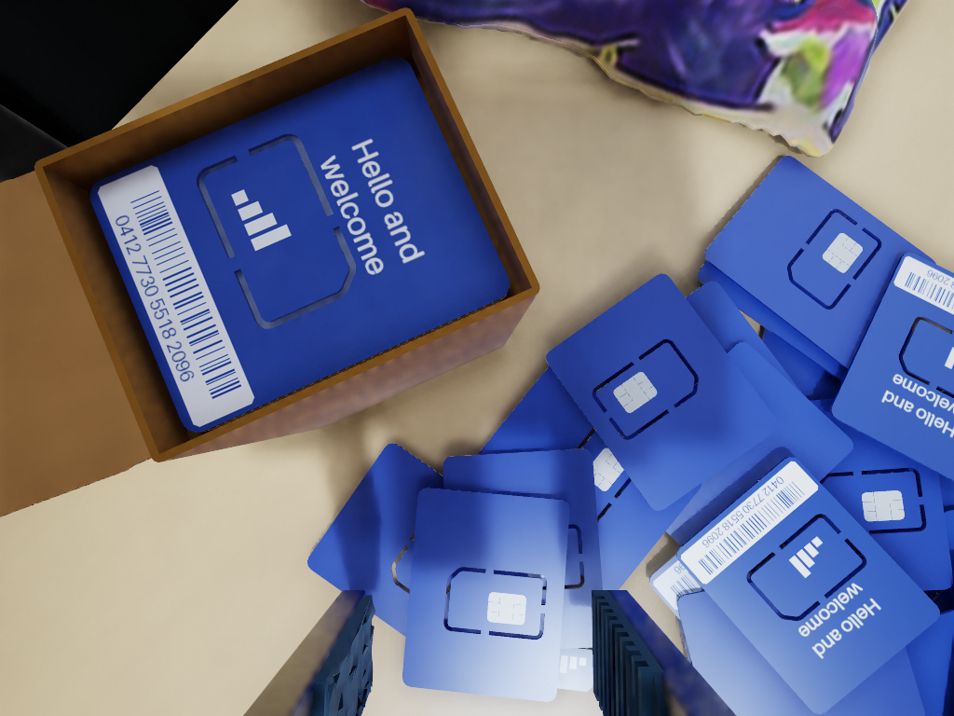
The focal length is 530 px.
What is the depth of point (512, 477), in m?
0.154
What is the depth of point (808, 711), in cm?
14.5
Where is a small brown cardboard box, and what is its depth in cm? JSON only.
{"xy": [189, 263], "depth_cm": 8.4}
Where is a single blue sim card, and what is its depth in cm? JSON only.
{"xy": [463, 516], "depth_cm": 15.3}
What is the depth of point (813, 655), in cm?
14.4
